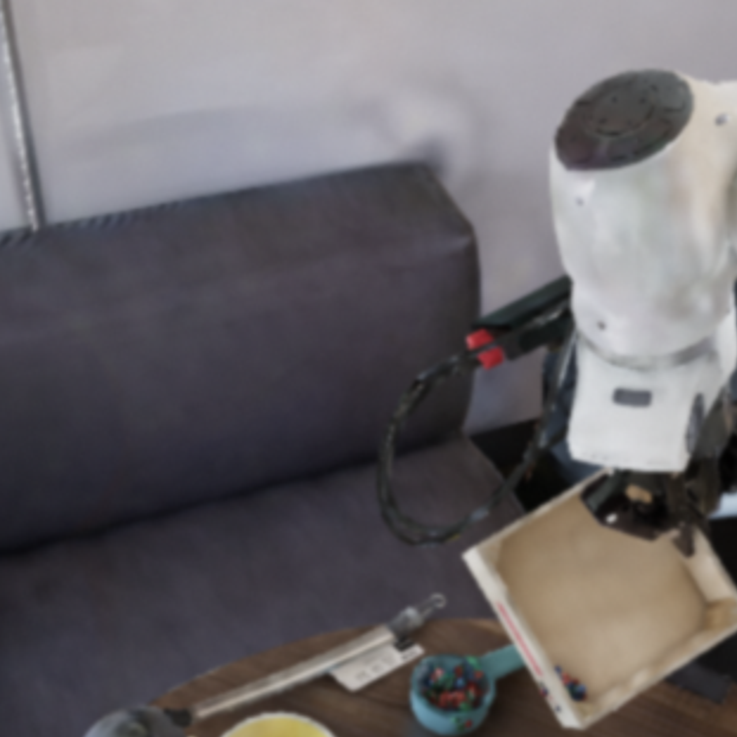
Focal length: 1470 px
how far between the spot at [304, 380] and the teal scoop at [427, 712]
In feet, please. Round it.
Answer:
3
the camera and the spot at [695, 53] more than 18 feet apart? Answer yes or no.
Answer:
No.
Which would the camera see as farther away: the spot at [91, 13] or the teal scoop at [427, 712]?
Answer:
spot at [91, 13]
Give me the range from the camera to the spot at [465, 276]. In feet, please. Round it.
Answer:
7
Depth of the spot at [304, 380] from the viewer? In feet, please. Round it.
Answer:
7
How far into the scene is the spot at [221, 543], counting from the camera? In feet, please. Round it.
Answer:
7
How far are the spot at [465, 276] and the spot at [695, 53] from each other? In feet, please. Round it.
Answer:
2
